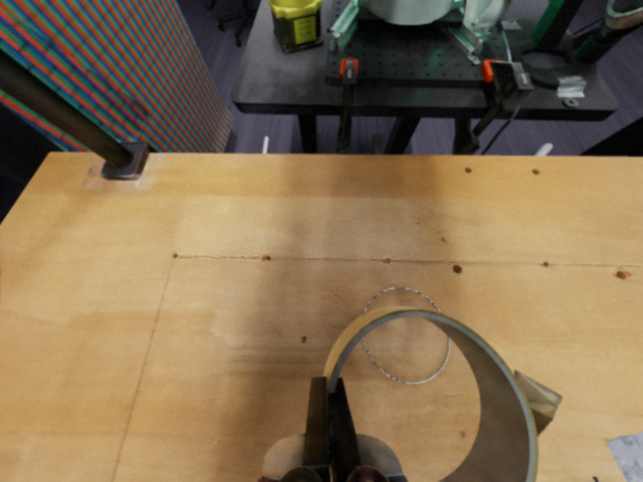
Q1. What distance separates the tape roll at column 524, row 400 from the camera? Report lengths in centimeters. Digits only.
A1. 7.6

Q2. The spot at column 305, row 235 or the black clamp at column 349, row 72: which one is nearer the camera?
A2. spot at column 305, row 235

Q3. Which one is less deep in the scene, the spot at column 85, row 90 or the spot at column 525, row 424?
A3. spot at column 525, row 424

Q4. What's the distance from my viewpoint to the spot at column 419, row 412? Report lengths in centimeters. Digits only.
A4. 15.3

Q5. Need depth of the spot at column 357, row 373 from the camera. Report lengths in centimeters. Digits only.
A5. 16.3

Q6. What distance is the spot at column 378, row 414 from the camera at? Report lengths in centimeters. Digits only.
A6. 15.3

